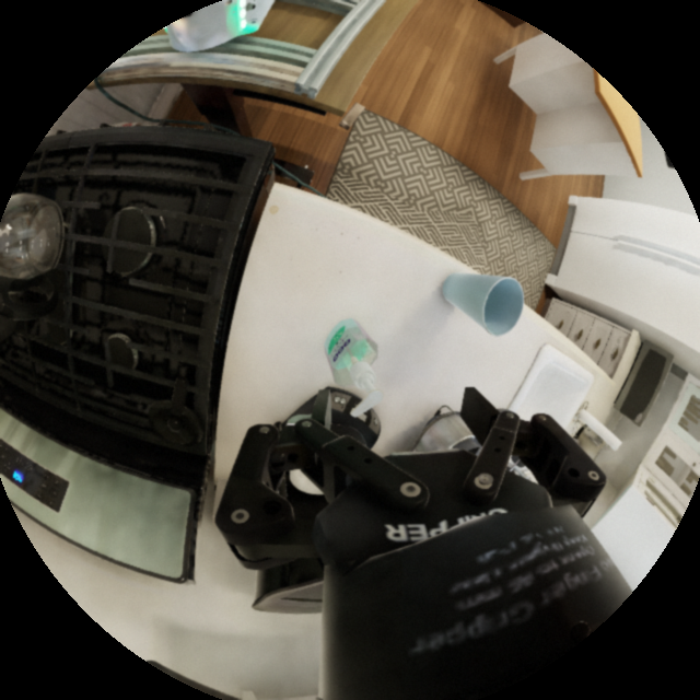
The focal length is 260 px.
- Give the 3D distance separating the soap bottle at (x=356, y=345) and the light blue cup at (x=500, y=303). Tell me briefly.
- approx 25.1cm
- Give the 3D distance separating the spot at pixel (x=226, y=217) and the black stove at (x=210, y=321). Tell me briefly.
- approx 14.4cm
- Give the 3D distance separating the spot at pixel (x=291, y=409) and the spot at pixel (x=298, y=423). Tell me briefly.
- approx 36.1cm
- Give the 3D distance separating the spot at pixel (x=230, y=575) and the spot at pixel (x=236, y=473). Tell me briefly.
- approx 51.3cm
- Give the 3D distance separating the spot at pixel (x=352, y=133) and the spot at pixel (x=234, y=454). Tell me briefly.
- approx 140.3cm
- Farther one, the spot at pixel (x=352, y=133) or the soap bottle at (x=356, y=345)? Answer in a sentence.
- The farther one is the spot at pixel (x=352, y=133).
